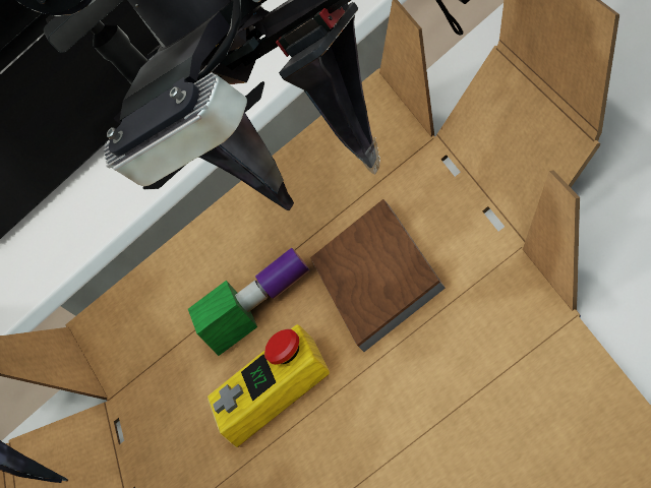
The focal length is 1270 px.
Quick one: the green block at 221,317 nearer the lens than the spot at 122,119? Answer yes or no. no
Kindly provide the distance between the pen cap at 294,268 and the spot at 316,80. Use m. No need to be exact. 0.19 m
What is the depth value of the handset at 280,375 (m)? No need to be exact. 0.74 m
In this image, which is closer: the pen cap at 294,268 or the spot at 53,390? the pen cap at 294,268
